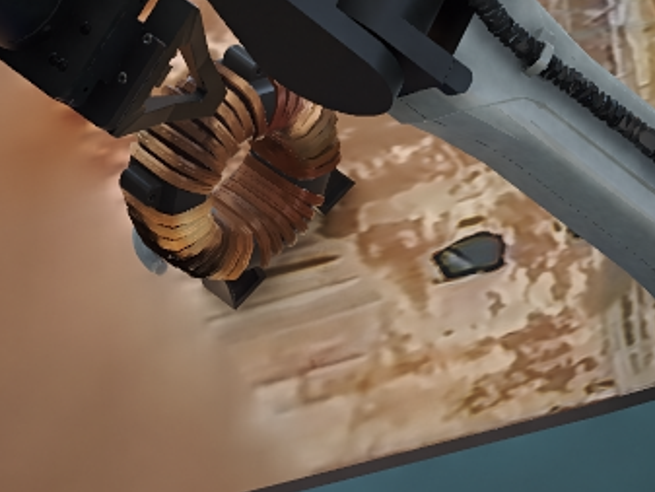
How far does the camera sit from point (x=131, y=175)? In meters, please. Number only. 1.74
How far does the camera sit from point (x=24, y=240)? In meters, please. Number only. 1.88
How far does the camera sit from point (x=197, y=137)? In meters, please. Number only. 1.73
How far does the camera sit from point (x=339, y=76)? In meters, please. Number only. 1.41
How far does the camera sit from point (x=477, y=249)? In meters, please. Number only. 1.78
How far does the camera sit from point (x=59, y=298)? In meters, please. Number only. 1.86
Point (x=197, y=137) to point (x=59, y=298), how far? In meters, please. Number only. 0.17
